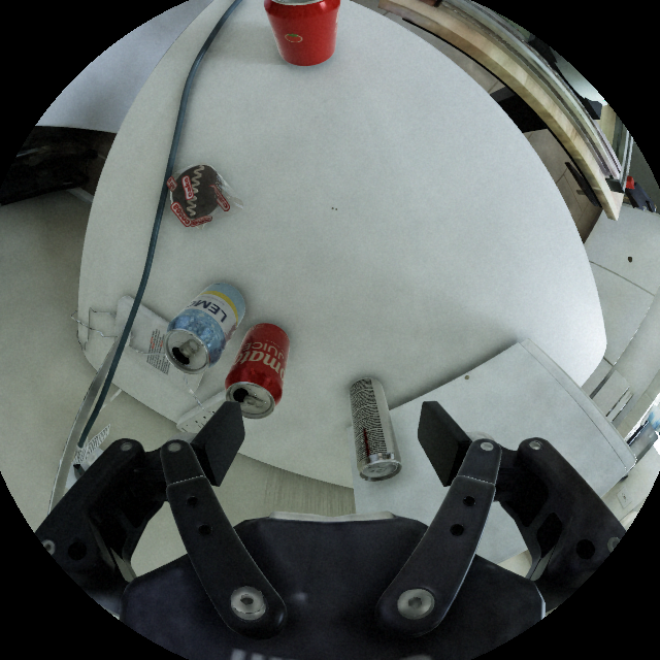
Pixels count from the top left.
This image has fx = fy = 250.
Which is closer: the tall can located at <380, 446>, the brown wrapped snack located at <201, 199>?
The brown wrapped snack
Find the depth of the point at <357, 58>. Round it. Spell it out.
Sixteen centimetres
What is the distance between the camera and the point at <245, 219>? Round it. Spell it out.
Twenty-six centimetres
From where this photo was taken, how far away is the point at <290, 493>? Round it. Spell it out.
Forty-eight centimetres
